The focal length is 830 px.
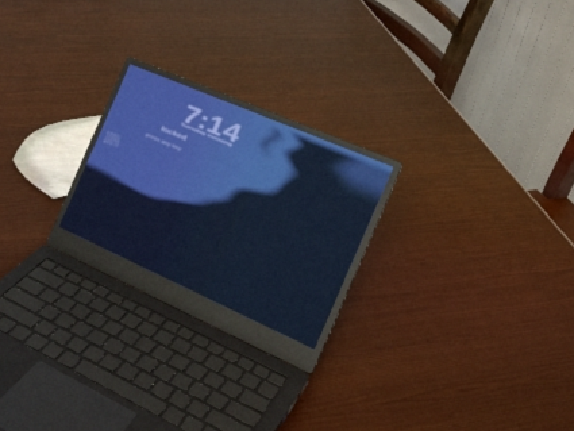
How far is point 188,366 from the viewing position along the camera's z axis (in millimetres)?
790

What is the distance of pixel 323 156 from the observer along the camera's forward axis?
2.723 ft

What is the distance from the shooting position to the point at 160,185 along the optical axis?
0.868 m

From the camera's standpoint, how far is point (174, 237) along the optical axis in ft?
2.811

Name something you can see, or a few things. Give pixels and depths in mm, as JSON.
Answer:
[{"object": "laptop", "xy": [101, 384], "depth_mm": 755}]

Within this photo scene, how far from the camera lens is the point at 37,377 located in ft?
2.456

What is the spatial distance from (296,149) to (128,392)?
0.289m

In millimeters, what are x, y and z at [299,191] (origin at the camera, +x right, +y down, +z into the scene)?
(12, -24, 831)

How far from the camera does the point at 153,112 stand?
880mm

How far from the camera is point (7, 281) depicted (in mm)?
836

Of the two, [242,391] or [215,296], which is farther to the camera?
[215,296]

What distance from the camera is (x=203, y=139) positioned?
86.2 centimetres

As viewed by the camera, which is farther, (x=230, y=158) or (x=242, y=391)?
(x=230, y=158)

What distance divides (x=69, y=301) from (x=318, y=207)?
0.268 meters

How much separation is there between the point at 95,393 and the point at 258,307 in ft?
0.595

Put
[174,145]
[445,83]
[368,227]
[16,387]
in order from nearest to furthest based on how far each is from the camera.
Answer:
[16,387]
[368,227]
[174,145]
[445,83]

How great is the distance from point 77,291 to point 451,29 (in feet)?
3.644

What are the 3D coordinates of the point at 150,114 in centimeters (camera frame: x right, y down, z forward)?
(-14.6, -10.9, 88.0)
